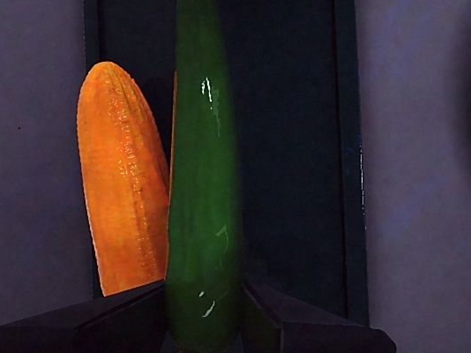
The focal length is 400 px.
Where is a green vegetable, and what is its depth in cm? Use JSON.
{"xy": [202, 262], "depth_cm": 14.5}
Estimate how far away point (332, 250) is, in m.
0.212
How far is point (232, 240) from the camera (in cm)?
15.1
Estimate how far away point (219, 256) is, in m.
0.147
